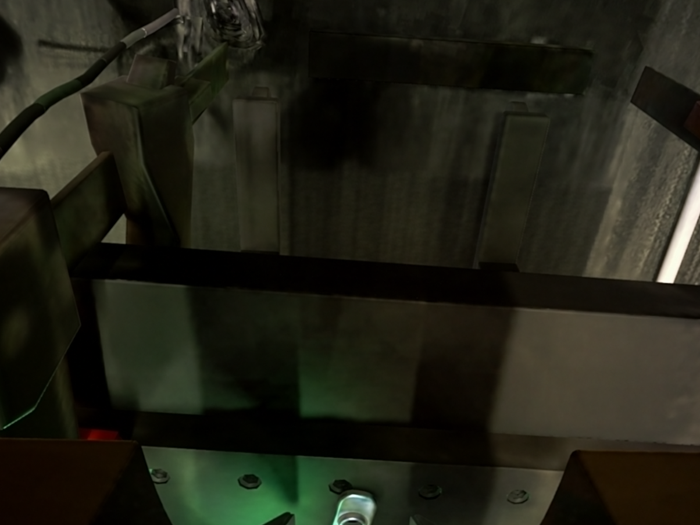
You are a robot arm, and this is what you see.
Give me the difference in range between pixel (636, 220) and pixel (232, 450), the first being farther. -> 91.4 centimeters
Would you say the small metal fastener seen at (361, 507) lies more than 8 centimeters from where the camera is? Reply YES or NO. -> YES
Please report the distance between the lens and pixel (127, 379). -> 15.5 centimeters
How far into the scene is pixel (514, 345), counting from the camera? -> 14.7 centimeters
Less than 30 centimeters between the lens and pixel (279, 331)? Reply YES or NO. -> YES
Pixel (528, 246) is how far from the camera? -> 109.7 centimeters
